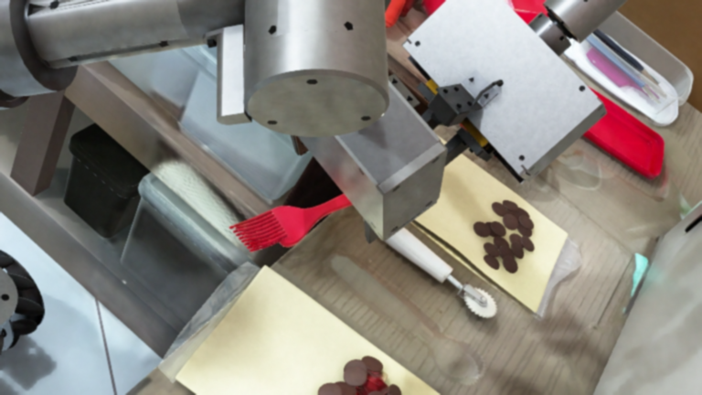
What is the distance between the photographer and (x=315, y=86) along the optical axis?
296 millimetres

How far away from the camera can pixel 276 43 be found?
295 millimetres

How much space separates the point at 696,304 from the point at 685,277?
0.107 meters

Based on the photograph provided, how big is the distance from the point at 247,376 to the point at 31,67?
1.488 feet

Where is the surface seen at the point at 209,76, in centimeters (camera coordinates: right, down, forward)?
(-23.1, -19.8, 139.2)

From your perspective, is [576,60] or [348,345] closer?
[348,345]

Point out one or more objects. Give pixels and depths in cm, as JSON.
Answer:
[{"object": "red pastry brush", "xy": [265, 231], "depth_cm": 61.6}, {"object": "brown chocolate chips", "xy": [360, 368], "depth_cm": 78.5}, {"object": "white pastry wheel cutter", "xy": [430, 261], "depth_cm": 91.4}, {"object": "pale yellow sheet", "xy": [465, 205], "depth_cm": 103.4}, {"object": "white plastic tub lid", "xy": [671, 112], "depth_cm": 144.3}]

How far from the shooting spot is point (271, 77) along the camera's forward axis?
292 millimetres

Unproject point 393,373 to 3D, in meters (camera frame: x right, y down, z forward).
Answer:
(0.041, 0.168, 0.813)

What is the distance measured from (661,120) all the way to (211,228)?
2.652 ft

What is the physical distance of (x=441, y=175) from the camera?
1.590ft

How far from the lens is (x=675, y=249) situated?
3.489 feet

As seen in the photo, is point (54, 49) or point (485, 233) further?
point (485, 233)

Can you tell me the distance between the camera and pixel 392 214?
48.4 centimetres

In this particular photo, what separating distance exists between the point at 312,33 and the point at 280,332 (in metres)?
0.531

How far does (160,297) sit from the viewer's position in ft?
5.589

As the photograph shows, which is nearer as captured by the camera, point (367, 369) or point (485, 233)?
point (367, 369)

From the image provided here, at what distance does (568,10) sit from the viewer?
653 mm
